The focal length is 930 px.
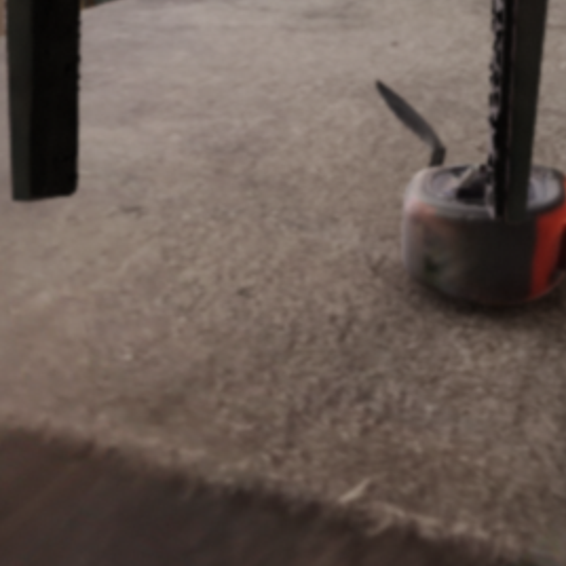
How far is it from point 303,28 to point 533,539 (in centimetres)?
63.1

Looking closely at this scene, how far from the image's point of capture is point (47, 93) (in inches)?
7.80

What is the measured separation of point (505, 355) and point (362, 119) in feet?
0.893

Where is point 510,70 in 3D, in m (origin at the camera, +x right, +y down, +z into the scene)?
(0.045, -0.042, 0.180)

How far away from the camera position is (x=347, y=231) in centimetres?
41.0

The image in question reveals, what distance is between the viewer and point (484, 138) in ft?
1.700

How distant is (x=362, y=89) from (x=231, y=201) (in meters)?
0.209

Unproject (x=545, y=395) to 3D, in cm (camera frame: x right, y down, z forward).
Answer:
(8.2, 3.5, 29.4)

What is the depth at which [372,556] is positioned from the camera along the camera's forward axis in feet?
0.824

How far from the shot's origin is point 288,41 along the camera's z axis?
754mm

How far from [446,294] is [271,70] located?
36.5 cm

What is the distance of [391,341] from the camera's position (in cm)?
32.6

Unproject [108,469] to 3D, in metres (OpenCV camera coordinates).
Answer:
(-0.051, 0.054, 0.280)

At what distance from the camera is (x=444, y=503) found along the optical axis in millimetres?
252

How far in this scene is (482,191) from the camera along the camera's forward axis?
339 millimetres

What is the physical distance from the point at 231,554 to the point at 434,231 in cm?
13.4

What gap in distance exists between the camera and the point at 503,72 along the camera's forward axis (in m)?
0.180
